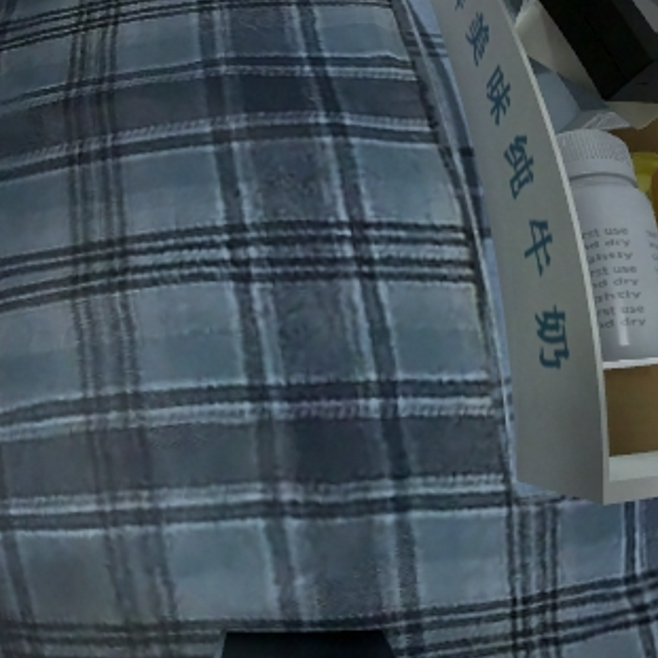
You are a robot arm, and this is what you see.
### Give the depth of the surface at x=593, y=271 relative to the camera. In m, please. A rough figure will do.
It's roughly 0.11 m from the lens.

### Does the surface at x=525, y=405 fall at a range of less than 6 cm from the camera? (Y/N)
N

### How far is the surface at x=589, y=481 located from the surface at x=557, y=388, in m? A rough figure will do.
Somewhere around 0.02 m.

